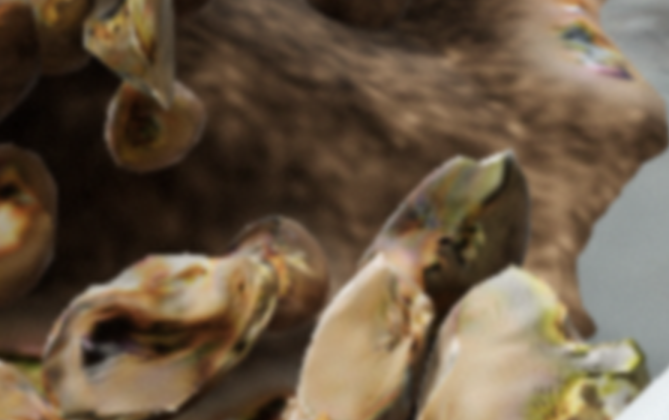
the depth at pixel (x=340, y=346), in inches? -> 14.5 inches
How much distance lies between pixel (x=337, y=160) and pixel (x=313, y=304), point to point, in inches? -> 2.7 inches
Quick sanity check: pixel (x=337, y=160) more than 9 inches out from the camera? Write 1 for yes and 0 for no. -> 1
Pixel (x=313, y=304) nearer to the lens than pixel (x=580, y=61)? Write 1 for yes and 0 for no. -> 1
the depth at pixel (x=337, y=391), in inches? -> 14.2 inches
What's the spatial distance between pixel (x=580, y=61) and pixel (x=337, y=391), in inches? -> 8.5 inches
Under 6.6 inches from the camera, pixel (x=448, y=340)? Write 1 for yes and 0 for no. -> 0
